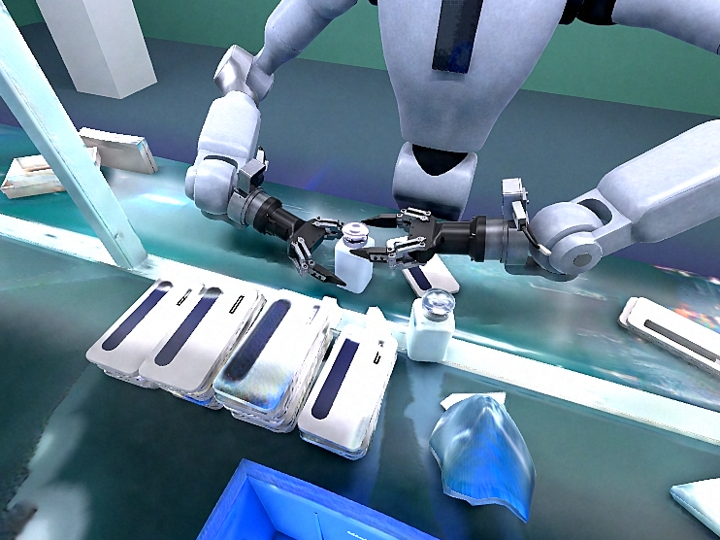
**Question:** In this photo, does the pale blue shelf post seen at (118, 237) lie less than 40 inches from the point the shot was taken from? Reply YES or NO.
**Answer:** YES

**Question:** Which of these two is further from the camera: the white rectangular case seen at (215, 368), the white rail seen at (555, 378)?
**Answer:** white rail

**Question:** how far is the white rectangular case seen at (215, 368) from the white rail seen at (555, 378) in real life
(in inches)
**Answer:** 18.2

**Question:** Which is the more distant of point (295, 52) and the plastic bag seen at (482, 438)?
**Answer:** point (295, 52)

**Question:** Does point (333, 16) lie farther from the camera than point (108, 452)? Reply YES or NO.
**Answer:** YES

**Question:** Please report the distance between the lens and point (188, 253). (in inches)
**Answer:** 28.0

